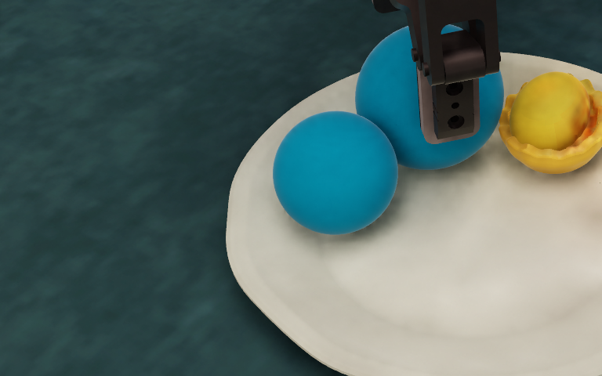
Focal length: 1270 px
Give the depth of the small blue ball at pixel <346, 154> relative to the camera. Measure in centimetres. Round it.
Around 49 cm

Do you know how wide the small blue ball at pixel <346, 154> is, in centimetres? Round it.
Around 5 cm

